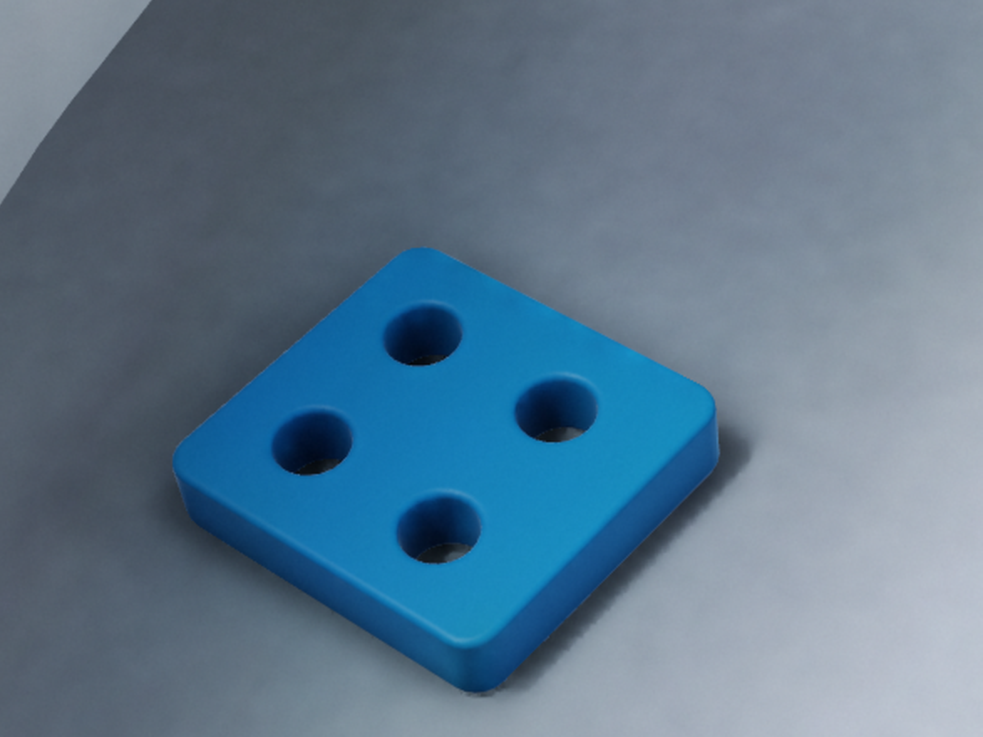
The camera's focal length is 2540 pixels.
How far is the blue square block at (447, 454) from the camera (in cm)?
30.7
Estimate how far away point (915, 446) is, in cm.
29.3
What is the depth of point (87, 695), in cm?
28.9
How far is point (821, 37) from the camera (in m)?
0.337
